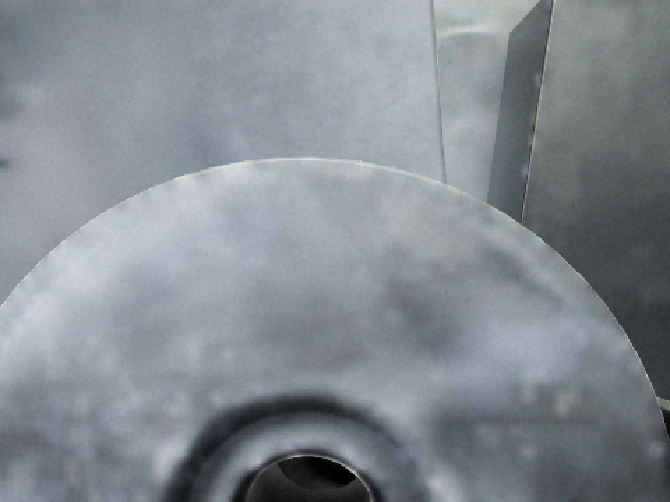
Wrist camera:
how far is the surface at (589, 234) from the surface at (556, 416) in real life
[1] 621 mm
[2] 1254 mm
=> 1
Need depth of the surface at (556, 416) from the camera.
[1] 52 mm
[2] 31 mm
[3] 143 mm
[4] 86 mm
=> 4
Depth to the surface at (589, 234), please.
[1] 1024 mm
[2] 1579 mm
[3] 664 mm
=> 3
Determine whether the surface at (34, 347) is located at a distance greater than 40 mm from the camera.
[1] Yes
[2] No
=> 1
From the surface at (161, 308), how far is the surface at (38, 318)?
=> 16 mm
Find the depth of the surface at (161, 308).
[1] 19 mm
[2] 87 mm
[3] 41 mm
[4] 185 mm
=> 2
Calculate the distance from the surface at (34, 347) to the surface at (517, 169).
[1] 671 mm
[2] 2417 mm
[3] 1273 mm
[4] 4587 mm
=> 1
